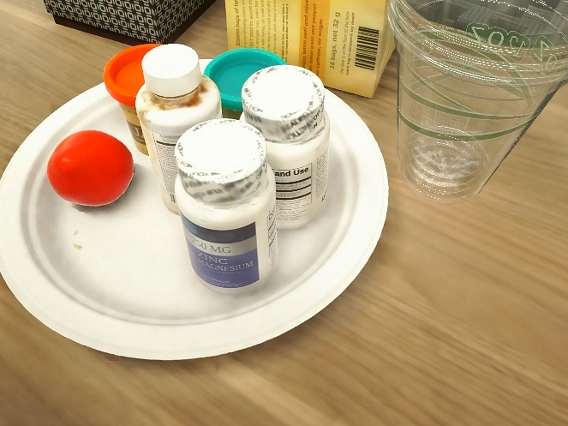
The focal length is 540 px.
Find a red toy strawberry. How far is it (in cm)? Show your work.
Location: (72, 165)
Opposite edges: (50, 156), (131, 180)
Size in pixels = sqrt((131 - 50)^2 + (180 - 156)^2) = 84 px
Real size ≈ 4.6 cm
Distance = focal length * real size / size in pixels = 540 * 4.6 / 84 = 29.6 cm
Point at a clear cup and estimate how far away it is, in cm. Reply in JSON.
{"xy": [556, 2], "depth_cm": 26.3}
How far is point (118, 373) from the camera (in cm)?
25.2
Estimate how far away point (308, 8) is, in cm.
34.5
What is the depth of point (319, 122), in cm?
25.7
